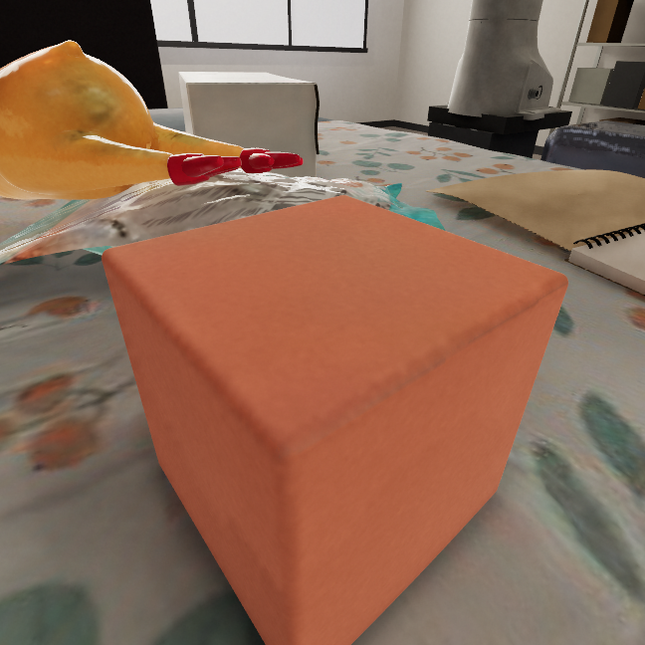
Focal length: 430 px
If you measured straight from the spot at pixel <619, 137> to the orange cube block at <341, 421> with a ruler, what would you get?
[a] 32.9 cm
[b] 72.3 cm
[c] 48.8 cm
b
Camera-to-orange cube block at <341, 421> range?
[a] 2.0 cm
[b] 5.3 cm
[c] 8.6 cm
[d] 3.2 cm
b
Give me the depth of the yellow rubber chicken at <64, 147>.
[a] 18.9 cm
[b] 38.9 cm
a
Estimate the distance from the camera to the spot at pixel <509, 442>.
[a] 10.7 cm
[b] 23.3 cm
a
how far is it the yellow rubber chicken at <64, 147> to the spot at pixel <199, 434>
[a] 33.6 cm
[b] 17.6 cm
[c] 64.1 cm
b
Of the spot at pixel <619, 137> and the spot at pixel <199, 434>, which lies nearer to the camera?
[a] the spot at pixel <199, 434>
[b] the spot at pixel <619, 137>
a
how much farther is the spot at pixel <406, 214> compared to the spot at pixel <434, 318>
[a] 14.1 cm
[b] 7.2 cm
a
